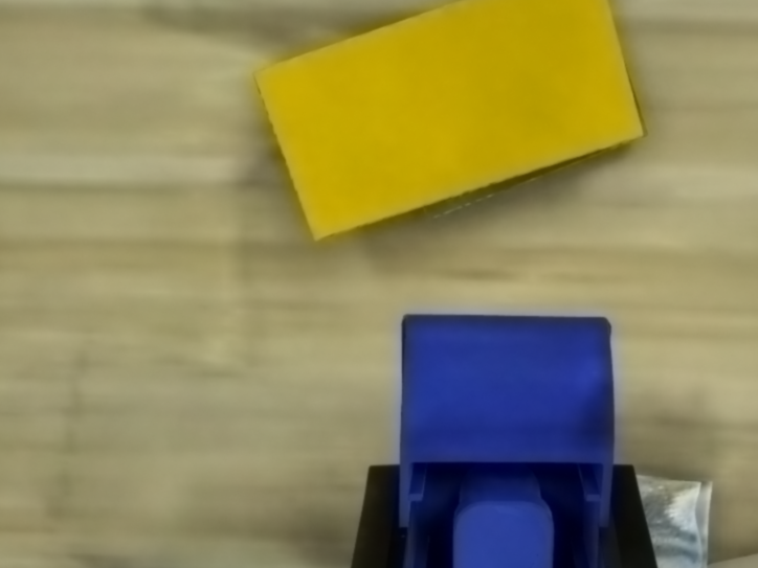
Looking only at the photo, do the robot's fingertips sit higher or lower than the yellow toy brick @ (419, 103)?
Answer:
lower
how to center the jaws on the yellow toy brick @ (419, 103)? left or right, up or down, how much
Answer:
1.5cm to the left; 5.8cm up
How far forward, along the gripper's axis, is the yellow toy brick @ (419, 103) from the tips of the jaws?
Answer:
4.3cm
